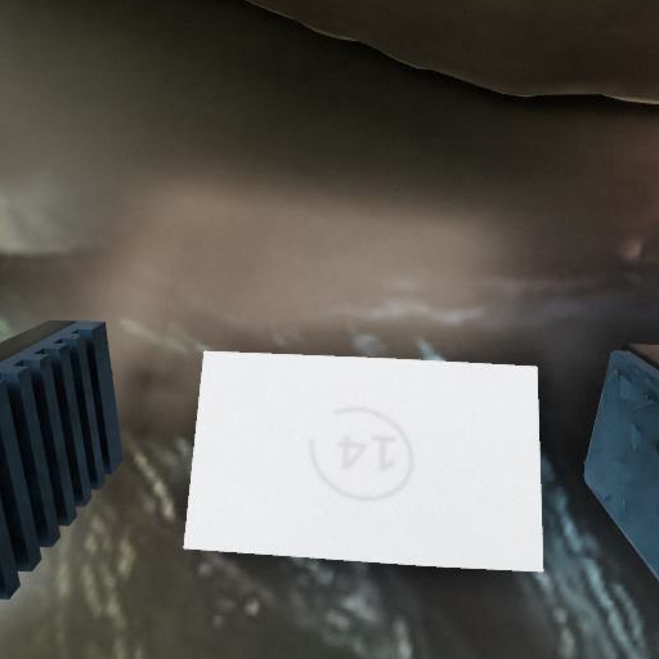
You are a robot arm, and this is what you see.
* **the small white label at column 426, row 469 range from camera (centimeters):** 8.2
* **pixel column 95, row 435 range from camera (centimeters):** 7.2
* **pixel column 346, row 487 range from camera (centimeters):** 8.2
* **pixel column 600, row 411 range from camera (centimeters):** 7.3
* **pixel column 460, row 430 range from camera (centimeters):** 8.3
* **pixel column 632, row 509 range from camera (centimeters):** 6.2
